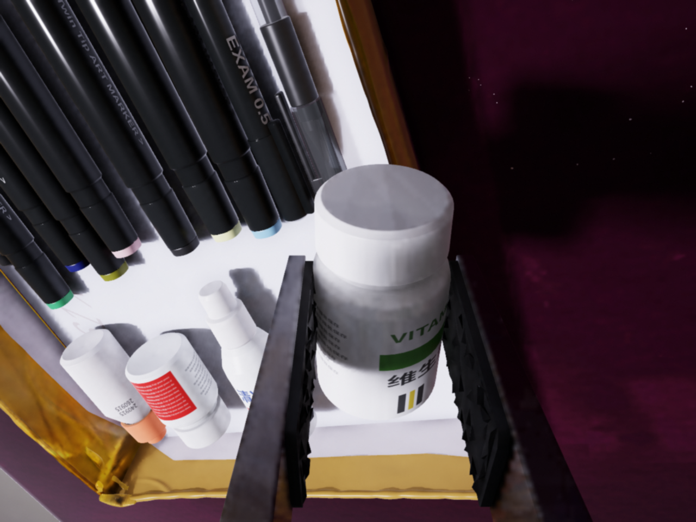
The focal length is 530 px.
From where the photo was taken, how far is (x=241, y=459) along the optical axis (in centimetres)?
8.1

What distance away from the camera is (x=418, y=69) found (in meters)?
0.175

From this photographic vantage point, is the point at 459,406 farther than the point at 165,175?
No

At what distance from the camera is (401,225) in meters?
0.105

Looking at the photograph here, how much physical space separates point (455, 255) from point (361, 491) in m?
0.131

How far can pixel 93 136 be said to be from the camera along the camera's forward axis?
21.6 centimetres

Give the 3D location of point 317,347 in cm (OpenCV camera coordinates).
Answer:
(-0.8, 2.3, 13.8)

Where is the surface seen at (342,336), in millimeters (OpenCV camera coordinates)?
(-1, 18, 122)

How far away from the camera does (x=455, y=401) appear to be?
4.61 inches

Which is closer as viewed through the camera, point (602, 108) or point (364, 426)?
point (602, 108)

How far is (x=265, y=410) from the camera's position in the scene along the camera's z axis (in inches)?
3.51

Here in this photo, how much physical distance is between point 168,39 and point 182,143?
0.036 meters

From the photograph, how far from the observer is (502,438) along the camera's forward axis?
8.7 cm

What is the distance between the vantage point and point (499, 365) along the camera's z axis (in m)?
0.098

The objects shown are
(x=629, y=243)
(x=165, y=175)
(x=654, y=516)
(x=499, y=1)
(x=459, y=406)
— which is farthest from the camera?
(x=654, y=516)

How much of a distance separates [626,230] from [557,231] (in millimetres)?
24

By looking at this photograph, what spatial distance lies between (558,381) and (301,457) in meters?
0.186
